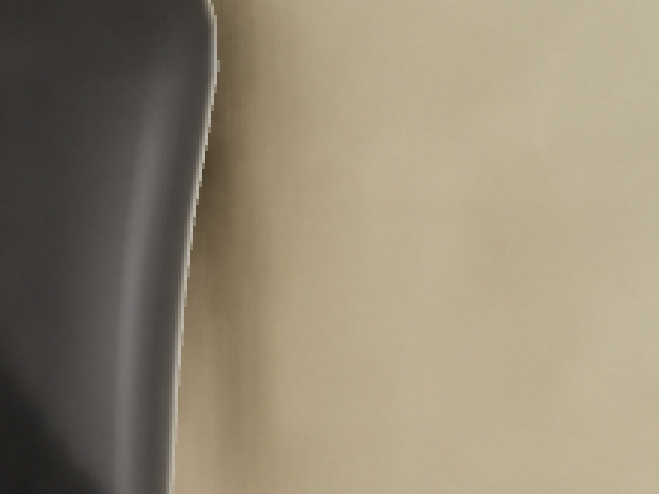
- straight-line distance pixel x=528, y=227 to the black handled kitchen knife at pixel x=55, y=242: 3.4 cm.
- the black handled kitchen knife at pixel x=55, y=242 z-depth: 8.6 cm.
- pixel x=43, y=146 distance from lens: 8.4 cm.
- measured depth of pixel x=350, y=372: 10.9 cm.
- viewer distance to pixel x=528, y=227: 10.8 cm.
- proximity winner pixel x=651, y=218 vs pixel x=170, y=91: Pixel x=170, y=91.
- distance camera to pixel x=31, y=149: 8.4 cm.
